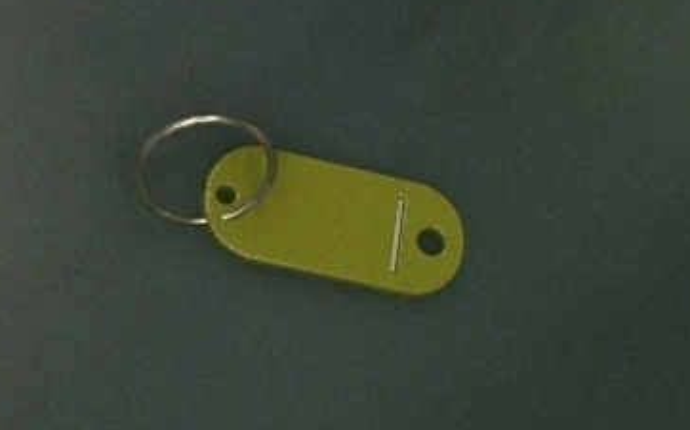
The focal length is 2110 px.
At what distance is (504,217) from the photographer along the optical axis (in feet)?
1.337

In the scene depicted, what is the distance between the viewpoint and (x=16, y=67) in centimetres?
38.8

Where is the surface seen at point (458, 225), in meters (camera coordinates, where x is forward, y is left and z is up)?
(0.401, -0.021, -0.002)

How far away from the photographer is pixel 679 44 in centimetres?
43.2

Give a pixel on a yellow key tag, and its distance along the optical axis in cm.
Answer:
[347,246], 39.3 cm

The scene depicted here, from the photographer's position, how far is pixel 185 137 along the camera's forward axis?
0.393 metres

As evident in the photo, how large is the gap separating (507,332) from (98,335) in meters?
0.078

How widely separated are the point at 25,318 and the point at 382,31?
92 mm

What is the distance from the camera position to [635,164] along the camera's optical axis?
0.420 meters

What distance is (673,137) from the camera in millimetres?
425

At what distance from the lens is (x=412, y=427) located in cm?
38.9

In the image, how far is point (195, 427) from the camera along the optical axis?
1.235 ft

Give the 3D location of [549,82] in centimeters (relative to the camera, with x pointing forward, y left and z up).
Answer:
(42.0, -4.1, 2.6)

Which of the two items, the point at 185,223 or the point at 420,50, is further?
the point at 420,50

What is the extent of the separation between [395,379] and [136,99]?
0.070 meters
